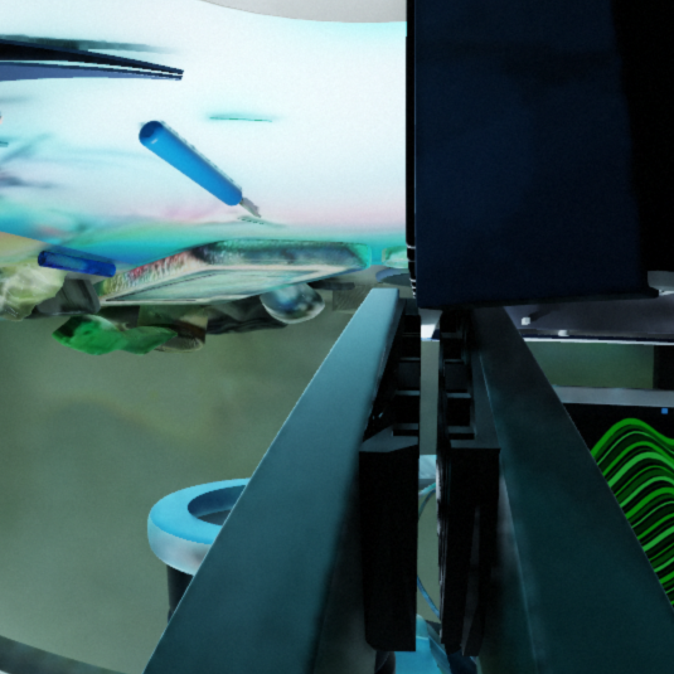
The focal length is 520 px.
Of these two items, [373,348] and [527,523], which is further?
[373,348]

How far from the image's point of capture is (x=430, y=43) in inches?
1.76

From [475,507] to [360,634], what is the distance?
0.013 meters

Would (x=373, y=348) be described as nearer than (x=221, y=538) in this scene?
No

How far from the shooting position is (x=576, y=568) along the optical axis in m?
0.023

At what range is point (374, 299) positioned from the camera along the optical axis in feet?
0.232

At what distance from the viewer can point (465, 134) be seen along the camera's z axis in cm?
4.1

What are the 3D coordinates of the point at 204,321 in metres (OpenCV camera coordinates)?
(-0.145, -0.018, 0.560)

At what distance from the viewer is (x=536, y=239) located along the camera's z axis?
35mm

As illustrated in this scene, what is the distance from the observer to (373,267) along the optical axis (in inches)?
15.60

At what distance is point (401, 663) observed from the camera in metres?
0.170

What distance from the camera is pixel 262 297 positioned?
43.7 cm

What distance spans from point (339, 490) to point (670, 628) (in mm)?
21

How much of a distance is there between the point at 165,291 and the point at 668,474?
18.07 inches

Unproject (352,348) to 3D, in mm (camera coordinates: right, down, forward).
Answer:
(2, 1, 54)

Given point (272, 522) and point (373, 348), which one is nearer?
point (272, 522)
